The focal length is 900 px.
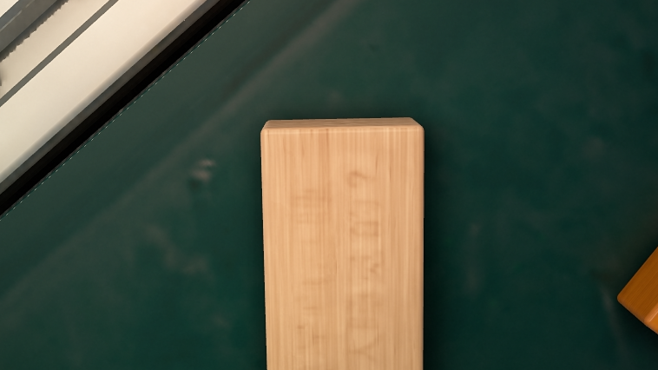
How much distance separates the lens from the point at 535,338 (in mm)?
157

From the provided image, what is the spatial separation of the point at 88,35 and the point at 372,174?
0.171 ft

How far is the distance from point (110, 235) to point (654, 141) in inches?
3.63

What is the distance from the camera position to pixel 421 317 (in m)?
0.141

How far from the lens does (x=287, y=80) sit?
5.86 inches

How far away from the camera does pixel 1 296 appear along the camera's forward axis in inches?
6.05

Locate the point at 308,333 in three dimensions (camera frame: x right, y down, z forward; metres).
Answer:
(-0.003, 0.023, 0.140)

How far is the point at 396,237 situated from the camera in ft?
0.454

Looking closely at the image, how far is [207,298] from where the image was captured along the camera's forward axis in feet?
0.507

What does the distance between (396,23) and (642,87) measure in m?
0.042

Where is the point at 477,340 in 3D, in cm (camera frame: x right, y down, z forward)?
(2.5, 2.7, 15.7)

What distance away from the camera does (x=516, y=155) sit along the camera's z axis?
5.97 inches

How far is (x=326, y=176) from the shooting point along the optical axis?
13.7 cm

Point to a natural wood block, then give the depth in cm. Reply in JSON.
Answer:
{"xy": [352, 341], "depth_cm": 14.1}

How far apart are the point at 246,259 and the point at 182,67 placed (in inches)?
1.34
